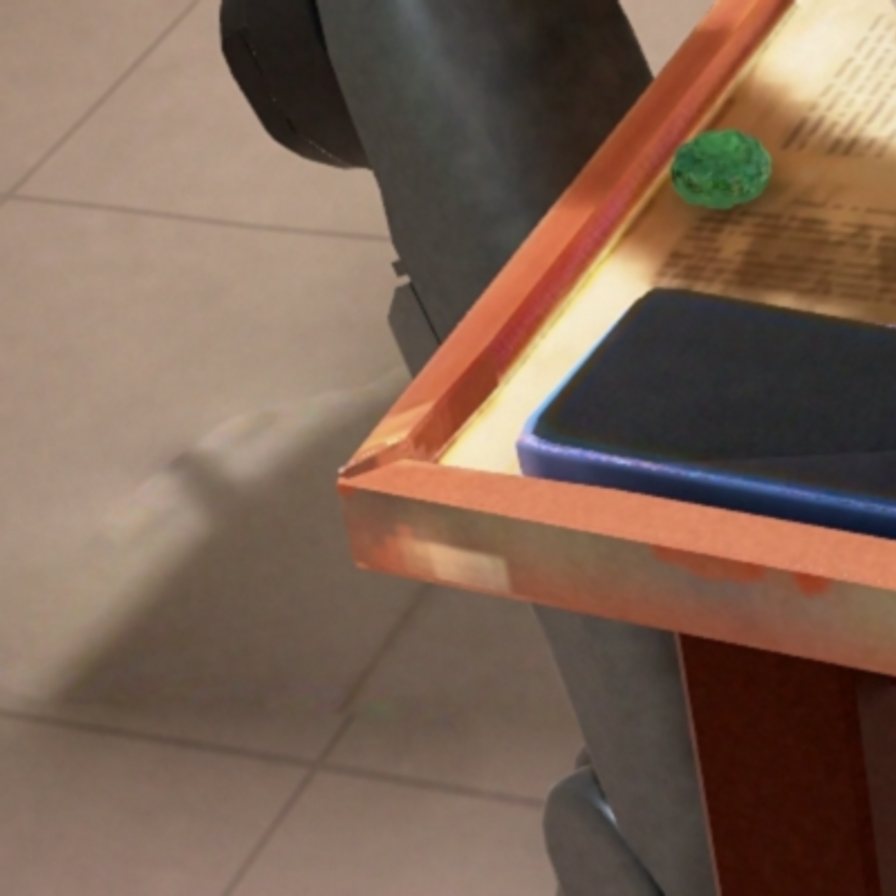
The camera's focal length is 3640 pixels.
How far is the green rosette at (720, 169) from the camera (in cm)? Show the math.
True size ≈ 2.5 cm
Edge pixels: (670, 169), (770, 169)
Apparent size = 770 − 670 = 100 px
Depth = focal length × true size / apparent size = 3640 × 2.5 / 100 = 91.0 cm
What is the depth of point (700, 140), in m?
0.934
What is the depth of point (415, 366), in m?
1.178
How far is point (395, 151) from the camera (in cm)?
112.9
